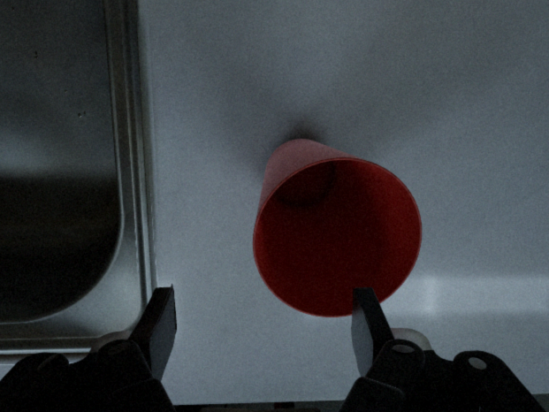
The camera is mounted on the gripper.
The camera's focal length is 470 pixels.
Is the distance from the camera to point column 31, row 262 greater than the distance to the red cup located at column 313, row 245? Yes.
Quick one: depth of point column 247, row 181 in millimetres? 389 mm.
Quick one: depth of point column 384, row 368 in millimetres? 125 mm.
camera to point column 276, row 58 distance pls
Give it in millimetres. 362 mm.
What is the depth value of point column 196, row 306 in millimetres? 420 mm.
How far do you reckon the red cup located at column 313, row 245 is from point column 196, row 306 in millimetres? 147 mm.
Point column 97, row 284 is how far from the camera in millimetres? 427 mm.
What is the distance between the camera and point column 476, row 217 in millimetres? 415 mm.
